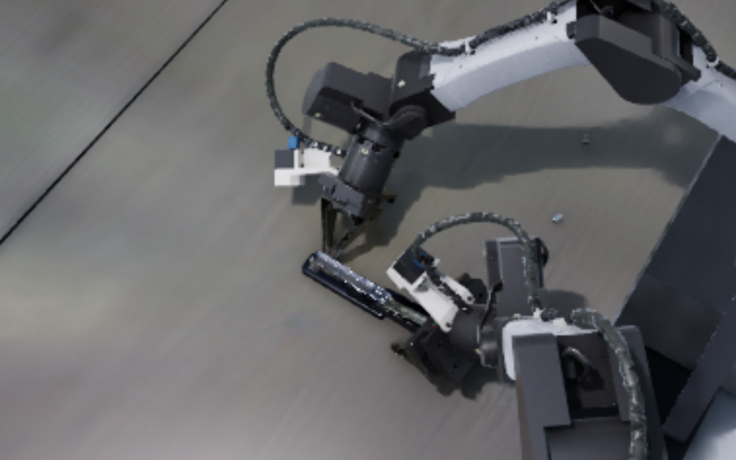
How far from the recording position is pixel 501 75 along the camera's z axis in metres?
1.076

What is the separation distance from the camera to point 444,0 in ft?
4.837

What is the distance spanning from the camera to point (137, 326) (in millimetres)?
1238

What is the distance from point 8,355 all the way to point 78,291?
0.110 m

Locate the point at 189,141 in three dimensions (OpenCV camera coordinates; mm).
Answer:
(-237, -118, 1370)

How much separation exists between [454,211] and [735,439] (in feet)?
2.997

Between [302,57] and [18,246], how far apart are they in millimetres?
457

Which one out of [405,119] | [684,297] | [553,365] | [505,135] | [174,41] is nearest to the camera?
[553,365]

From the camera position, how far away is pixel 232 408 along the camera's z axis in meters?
1.183

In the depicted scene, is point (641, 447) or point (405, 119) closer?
point (641, 447)

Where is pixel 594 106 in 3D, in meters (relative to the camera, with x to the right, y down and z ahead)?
(0.299, -0.163, 1.371)

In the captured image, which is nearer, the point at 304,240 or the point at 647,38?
the point at 647,38

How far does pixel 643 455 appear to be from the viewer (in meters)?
0.683

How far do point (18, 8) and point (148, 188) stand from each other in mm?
396

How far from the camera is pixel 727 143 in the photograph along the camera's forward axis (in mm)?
1928

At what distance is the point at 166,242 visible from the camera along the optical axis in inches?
50.95

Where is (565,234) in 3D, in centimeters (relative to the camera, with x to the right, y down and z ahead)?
(24.1, 0.5, 127.6)

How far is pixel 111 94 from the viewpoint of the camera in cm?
141.6

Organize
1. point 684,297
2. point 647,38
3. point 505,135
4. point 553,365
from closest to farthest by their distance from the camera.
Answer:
point 553,365 → point 647,38 → point 505,135 → point 684,297

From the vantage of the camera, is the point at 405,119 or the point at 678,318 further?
the point at 678,318

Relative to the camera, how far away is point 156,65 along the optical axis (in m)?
1.438

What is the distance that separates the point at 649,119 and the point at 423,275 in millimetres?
447

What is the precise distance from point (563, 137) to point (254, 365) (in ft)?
1.623
